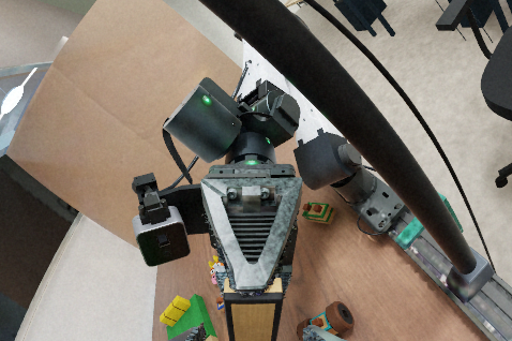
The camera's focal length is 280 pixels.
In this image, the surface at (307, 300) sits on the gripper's right.
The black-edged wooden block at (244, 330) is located 1.7 cm from the end effector's fingertips.
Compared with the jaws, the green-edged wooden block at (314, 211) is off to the right.
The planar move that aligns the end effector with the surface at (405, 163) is 9.0 cm right and 9.7 cm up.
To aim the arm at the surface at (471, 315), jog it 25.5 cm right and 8.9 cm down.
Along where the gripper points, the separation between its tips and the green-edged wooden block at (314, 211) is 41.8 cm.
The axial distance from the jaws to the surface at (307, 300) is 32.1 cm.
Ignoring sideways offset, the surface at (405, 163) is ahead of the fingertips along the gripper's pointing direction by 1.4 cm.
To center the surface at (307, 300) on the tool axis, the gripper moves 10.2 cm right and 16.4 cm down.
